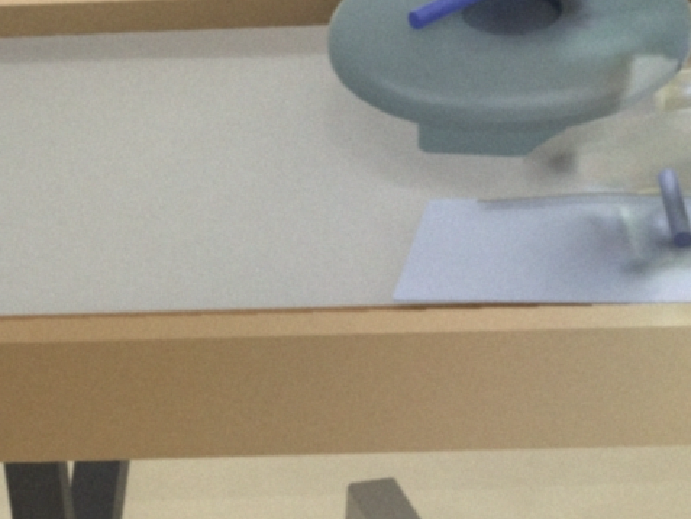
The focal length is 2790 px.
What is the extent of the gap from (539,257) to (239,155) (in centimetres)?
17.8

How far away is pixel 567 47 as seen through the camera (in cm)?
127.2

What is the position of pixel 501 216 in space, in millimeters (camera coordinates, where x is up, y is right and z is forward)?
(19, 68, 1214)

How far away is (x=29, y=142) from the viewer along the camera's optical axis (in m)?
1.313

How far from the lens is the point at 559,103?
123.9cm

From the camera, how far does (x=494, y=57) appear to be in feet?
4.162

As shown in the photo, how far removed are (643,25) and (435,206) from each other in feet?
0.470

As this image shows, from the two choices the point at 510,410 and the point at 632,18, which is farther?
the point at 632,18

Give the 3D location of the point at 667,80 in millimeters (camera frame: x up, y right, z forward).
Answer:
(81, 146, 1266)

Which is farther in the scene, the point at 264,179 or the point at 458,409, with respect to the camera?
the point at 264,179

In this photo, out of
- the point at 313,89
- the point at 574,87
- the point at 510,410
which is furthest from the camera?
the point at 313,89

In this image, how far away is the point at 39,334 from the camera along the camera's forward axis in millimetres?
1151

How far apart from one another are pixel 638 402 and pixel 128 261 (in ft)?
0.766

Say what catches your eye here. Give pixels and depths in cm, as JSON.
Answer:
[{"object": "translucent sheet", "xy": [632, 161], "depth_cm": 124.0}, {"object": "drawer", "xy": [160, 374], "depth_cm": 115.3}, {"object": "short grey-blue cylinder", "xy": [678, 221], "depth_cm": 118.6}, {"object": "grey reel", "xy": [571, 32], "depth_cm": 128.3}]

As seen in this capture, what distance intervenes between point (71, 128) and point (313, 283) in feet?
0.604

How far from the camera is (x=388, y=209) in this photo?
4.095 ft

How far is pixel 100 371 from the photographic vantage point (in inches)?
45.39

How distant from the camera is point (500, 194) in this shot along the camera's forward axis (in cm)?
122.0
